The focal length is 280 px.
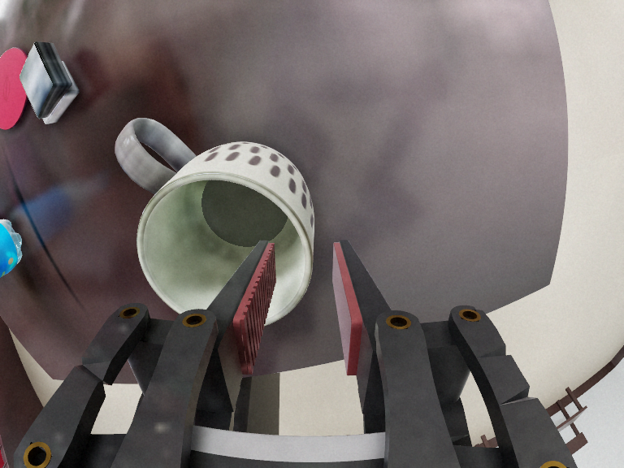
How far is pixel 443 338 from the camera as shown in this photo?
0.06m

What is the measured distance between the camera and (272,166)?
0.15 metres

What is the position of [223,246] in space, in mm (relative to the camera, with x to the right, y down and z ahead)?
(-73, 10, 224)

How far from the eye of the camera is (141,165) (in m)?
0.12

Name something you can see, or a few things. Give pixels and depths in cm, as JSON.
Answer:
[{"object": "small white-topped block", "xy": [42, 93], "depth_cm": 12.5}]

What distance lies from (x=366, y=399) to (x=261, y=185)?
93 millimetres

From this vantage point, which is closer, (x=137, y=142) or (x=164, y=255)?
(x=137, y=142)

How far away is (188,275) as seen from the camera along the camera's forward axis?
0.18 m

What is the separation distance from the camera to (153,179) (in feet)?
0.42

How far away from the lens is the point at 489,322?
5.7 cm

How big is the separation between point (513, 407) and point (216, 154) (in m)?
0.16

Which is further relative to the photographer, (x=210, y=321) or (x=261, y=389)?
(x=261, y=389)

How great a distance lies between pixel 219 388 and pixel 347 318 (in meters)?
0.04

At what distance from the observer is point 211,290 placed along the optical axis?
18.3 cm

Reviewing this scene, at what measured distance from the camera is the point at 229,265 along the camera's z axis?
218 millimetres

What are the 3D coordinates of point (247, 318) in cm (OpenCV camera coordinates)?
(-1.9, 2.4, 7.7)

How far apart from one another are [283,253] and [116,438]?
19.2 cm
